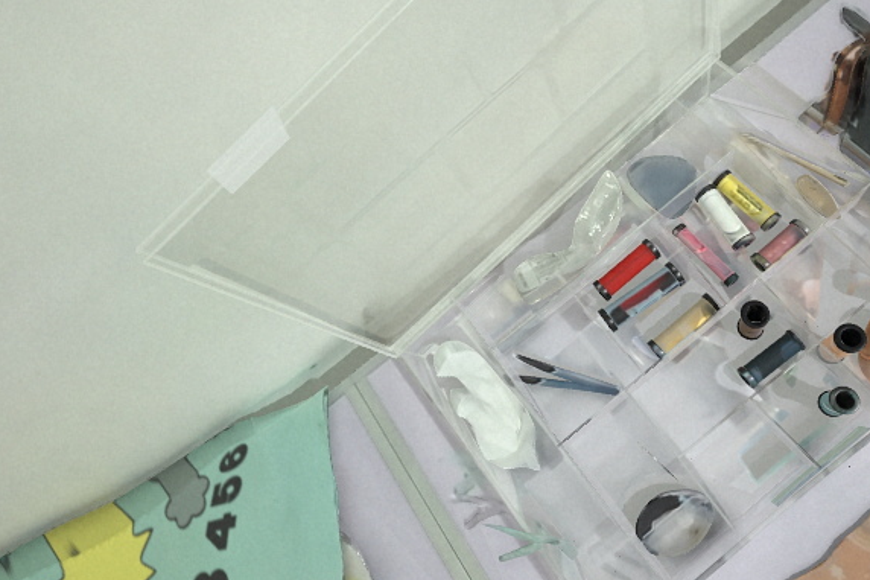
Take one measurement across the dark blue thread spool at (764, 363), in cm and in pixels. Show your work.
Real span ~ 4.9 cm
Opposite edges: (743, 380), (799, 338)
Span in the image = sqrt((799 - 743)**2 + (380 - 338)**2) = 70 px
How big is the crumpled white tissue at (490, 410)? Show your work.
Real span ~ 11.1 cm
Opposite edges: (447, 341), (526, 467)
Span in the image = sqrt((526 - 447)**2 + (467 - 341)**2) = 149 px
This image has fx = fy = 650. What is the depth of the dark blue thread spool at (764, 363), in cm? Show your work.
Depth = focal length * real span / span in the image = 650 * 4.9 / 70 = 45.5 cm
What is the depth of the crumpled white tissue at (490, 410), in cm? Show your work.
Depth = focal length * real span / span in the image = 650 * 11.1 / 149 = 48.4 cm
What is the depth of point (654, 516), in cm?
45.0
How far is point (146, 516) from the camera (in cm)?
51.1
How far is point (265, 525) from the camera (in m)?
0.50
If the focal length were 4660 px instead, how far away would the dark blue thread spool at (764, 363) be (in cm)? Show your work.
Depth = focal length * real span / span in the image = 4660 * 4.9 / 70 = 326.2 cm
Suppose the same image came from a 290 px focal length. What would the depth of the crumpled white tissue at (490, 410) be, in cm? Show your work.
Depth = focal length * real span / span in the image = 290 * 11.1 / 149 = 21.6 cm
